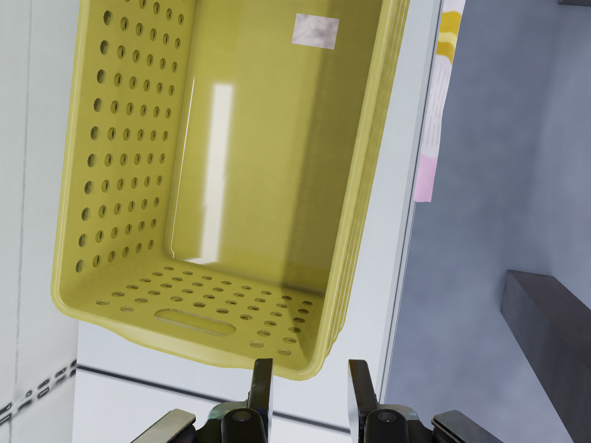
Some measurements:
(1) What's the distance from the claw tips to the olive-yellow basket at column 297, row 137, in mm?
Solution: Distance is 220 mm.
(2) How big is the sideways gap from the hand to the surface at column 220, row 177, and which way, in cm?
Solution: Close to 6.1 cm left.
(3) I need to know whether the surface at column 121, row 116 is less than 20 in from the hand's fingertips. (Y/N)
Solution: Y
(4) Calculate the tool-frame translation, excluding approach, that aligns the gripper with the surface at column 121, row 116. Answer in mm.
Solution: Move the gripper 113 mm left and 90 mm up.
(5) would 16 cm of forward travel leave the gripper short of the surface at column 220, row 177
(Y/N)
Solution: Y
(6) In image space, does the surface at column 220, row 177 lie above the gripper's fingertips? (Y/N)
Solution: Y.
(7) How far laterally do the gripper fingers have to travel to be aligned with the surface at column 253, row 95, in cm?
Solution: My estimate is 3.5 cm left.
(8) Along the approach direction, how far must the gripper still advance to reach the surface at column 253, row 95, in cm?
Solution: Roughly 21.8 cm.
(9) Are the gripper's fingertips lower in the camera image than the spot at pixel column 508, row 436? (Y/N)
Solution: N.
